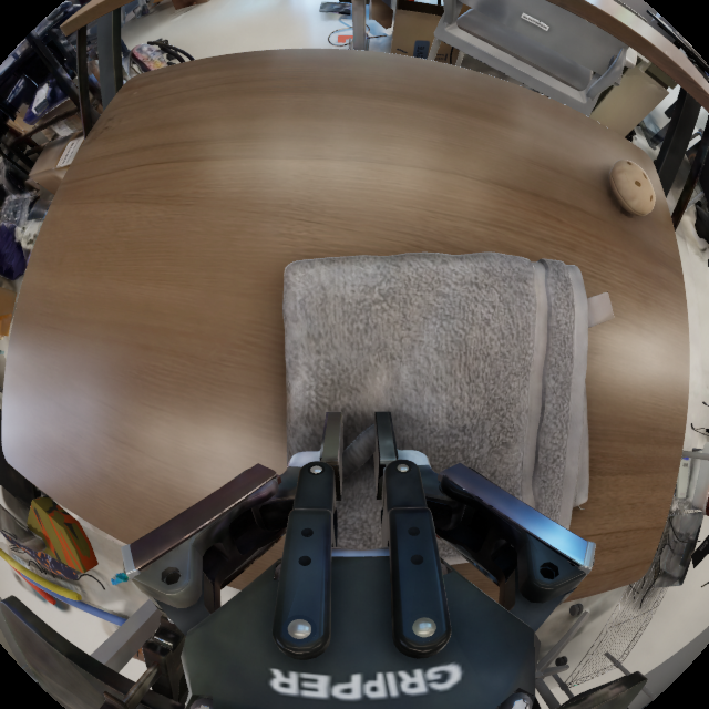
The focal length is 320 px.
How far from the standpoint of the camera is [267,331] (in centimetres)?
17.0

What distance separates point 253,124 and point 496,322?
0.222 metres

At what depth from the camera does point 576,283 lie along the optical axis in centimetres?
14.8

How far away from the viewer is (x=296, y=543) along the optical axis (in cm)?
6.8

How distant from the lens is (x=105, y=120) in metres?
0.196

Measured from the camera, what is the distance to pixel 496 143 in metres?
0.187

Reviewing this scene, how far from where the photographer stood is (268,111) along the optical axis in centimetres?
18.9

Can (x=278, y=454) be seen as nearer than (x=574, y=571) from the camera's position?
No

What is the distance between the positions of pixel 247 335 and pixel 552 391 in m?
0.172

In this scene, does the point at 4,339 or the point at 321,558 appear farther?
the point at 4,339

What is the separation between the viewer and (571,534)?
0.064m

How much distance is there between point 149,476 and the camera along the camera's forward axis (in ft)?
0.524

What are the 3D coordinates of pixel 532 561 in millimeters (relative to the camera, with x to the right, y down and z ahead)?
(46, 53, 60)

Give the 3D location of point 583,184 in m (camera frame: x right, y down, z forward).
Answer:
(0.188, -0.140, 0.185)

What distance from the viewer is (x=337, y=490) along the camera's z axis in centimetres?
11.3

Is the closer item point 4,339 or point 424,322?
point 424,322

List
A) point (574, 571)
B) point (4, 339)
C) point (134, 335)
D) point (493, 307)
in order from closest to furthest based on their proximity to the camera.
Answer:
point (574, 571) → point (493, 307) → point (134, 335) → point (4, 339)

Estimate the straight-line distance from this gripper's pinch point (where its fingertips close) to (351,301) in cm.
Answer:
6.1

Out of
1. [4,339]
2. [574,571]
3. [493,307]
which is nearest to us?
[574,571]

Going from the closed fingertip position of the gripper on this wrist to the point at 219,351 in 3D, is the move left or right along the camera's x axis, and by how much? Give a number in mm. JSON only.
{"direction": "left", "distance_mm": 78}

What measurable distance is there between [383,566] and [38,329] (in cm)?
30.3

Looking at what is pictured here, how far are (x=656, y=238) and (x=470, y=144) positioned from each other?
19.9 centimetres

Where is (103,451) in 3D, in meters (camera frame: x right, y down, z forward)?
(-0.172, 0.066, 0.161)

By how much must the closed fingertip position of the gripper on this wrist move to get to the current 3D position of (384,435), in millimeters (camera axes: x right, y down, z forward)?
(11, -4, -24)

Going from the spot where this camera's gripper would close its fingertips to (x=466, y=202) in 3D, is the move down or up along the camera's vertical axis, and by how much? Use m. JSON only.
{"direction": "up", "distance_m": 0.135}

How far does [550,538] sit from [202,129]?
0.317m

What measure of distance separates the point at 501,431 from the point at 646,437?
0.149 meters
